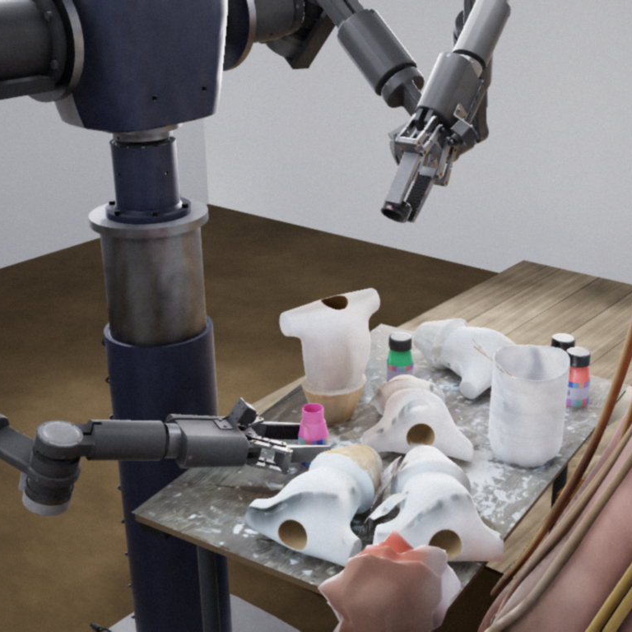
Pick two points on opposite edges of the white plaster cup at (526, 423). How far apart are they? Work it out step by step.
True span ≈ 16.1 cm
Endpoints: (524, 466), (532, 345)
Apparent span = sqrt((532 - 524)^2 + (466 - 345)^2) = 121 px
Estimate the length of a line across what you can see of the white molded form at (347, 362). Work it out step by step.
True span ≈ 15.2 cm
Endpoints: (325, 298), (359, 398)
Apparent span = sqrt((359 - 325)^2 + (398 - 298)^2) = 106 px
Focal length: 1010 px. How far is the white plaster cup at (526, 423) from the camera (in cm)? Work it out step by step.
Distance from the camera = focal length * true span / apparent span = 1010 * 16.1 / 121 = 134.4 cm
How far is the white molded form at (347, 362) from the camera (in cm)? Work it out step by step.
Distance from the camera = focal length * true span / apparent span = 1010 * 15.2 / 106 = 144.8 cm
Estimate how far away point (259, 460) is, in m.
1.27
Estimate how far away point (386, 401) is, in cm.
141.0
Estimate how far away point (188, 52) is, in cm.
146.2
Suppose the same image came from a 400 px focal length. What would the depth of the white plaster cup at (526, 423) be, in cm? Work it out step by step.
Distance from the camera = focal length * true span / apparent span = 400 * 16.1 / 121 = 53.2 cm
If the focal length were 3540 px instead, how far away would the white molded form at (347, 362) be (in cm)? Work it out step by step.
Distance from the camera = focal length * true span / apparent span = 3540 * 15.2 / 106 = 507.6 cm
